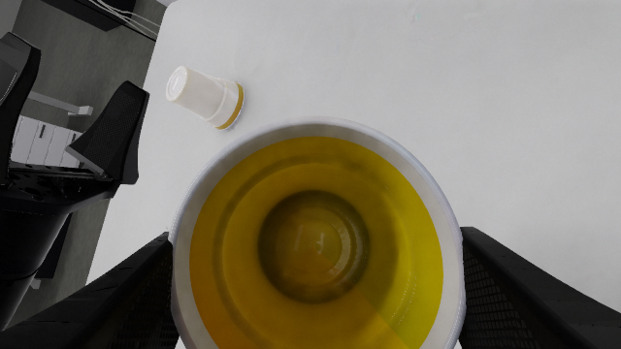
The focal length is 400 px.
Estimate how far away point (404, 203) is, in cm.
12.0
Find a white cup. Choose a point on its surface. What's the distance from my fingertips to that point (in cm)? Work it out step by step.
Where the fingertips would meet: pixel (317, 260), depth ≈ 10.7 cm
White cup: pixel (219, 112), depth ≈ 52.0 cm
Ahead = object depth - fingertip depth = 52.0 - 10.7 = 41.3 cm
Right of the fingertips ≈ -12.0 cm
Down from the fingertips ≈ -10.3 cm
Straight-line distance = √(ahead² + right² + down²) = √(41.3² + (-12.0)² + (-10.3)²) = 44.2 cm
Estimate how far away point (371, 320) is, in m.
0.131
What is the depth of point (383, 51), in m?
0.397
